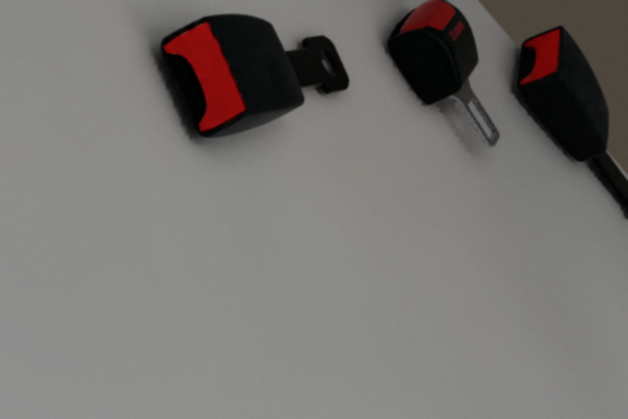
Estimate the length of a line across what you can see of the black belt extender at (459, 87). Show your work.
Real span ≈ 8.9 cm
Edge pixels: (410, 10), (495, 143)
Span in pixels = √((495 - 410)² + (143 - 10)²) = 158 px
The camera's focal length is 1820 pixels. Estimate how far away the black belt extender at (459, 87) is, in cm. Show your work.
Depth = focal length × real span / span in pixels = 1820 × 8.9 / 158 = 102.5 cm
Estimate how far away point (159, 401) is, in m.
0.726
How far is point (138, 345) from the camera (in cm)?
72.9
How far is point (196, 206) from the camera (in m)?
0.798
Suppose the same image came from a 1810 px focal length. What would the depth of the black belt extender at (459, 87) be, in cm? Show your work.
Depth = focal length × real span / span in pixels = 1810 × 8.9 / 158 = 102.0 cm
